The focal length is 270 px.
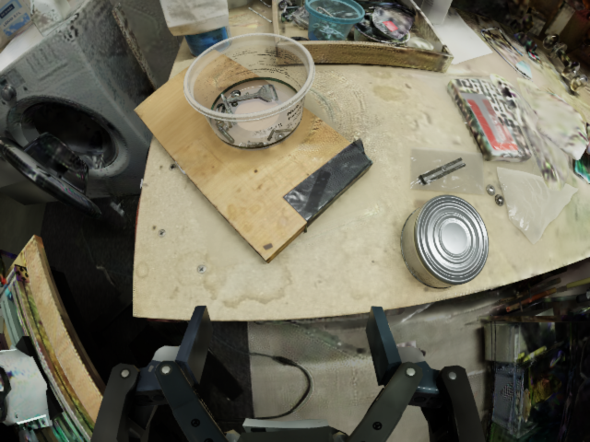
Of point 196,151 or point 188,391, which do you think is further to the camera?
point 196,151

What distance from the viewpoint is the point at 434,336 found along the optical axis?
3.397 feet

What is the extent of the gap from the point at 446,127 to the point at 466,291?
0.659 ft

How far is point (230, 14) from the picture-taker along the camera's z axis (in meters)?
0.36

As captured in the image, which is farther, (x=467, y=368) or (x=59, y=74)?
(x=467, y=368)

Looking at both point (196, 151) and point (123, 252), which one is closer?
point (196, 151)

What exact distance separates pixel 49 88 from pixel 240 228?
2.693ft

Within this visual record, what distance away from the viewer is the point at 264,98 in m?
0.26

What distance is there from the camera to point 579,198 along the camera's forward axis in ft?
0.83

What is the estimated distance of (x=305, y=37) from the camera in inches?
12.59

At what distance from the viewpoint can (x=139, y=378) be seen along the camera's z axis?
3.40 inches

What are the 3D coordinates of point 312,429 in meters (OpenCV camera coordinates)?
(0.006, 0.074, 0.073)

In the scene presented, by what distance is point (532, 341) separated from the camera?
73.6 cm

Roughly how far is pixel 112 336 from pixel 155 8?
1.37 meters

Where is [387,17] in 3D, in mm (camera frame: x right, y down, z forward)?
(134, -296, 288)

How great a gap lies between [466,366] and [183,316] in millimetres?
1372

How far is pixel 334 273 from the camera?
23.2 centimetres

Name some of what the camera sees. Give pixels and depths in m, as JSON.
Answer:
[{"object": "empty clear bag", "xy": [522, 201], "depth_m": 0.245}, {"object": "clear plastic bowl", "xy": [223, 60], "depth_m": 0.228}, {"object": "tuna can", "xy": [440, 238], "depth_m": 0.209}, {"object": "wooden board", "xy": [266, 203], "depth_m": 0.233}, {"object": "washing machine door", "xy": [48, 159], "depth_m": 0.583}]
